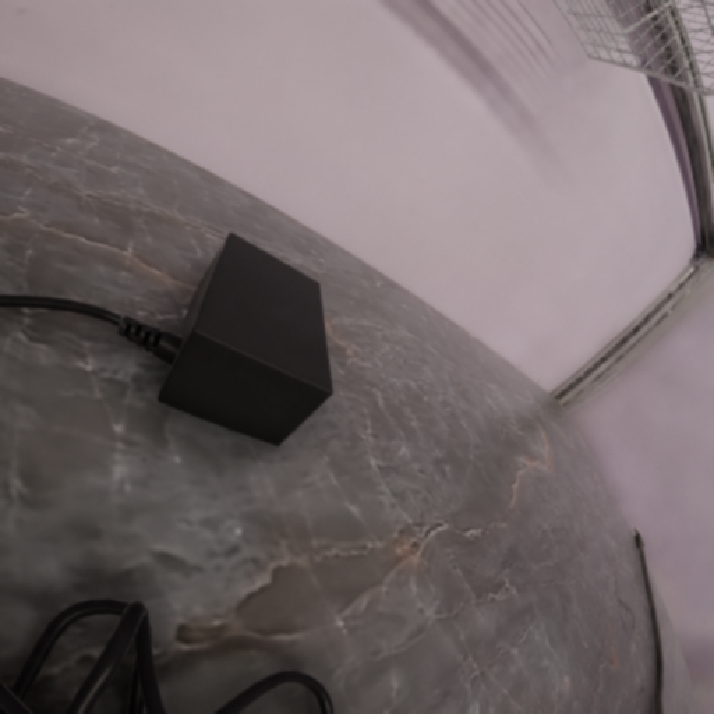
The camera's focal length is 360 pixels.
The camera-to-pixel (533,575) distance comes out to 131mm.
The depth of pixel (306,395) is 82mm.
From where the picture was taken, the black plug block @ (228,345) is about 69mm away.
